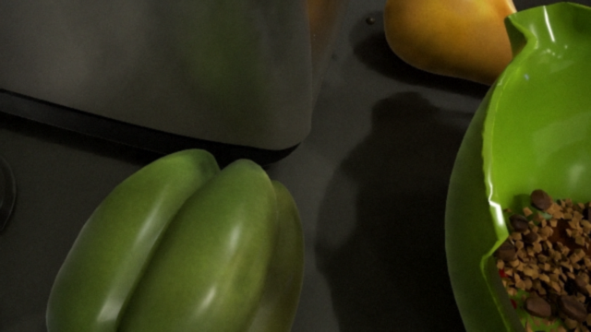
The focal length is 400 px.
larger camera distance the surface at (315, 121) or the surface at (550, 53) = The surface at (315, 121)
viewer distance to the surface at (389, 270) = 19.3 cm
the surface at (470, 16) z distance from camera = 21.3 cm
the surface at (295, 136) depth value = 17.4 cm
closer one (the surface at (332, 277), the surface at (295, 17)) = The surface at (295, 17)
